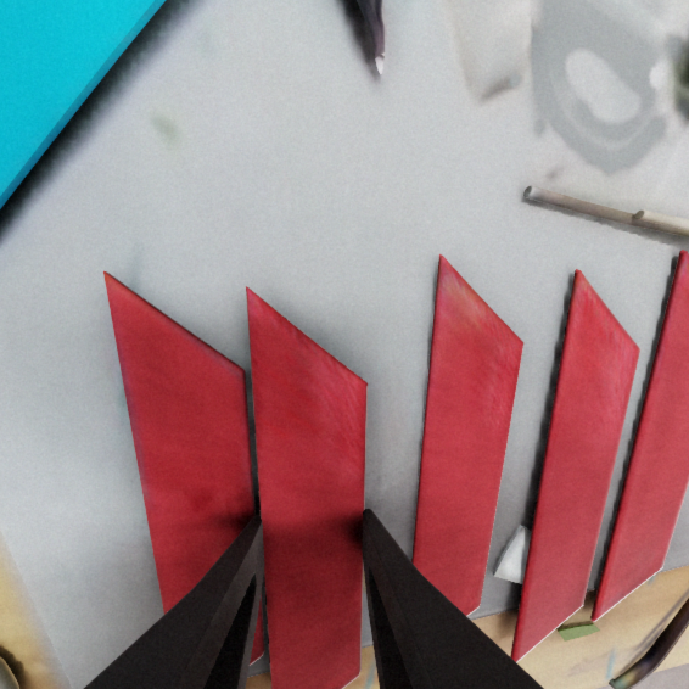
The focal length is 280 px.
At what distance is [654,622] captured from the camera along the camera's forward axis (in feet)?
0.522

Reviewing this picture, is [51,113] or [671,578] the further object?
[671,578]

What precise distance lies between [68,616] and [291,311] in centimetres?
13.0

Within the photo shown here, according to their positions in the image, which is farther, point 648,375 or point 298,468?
point 648,375

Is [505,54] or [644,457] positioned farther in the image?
[644,457]

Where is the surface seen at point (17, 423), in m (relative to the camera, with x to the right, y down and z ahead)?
(-0.093, 0.022, 0.078)

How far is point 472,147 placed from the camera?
0.079 metres

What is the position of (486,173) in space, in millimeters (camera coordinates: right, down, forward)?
(42, -51, 81)

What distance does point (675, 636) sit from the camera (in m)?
0.158

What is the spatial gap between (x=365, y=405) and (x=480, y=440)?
0.048 m

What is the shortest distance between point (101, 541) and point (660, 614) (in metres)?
0.269

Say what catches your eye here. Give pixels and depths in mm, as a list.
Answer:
- red strip [314, 476]: 87 mm
- white scrap [510, 570]: 122 mm

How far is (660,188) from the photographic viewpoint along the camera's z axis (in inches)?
3.60

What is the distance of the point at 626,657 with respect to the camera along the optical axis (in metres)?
0.163

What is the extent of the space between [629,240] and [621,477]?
0.099m

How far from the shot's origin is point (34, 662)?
0.335ft

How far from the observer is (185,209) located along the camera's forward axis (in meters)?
0.071

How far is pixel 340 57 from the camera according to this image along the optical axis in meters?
0.068
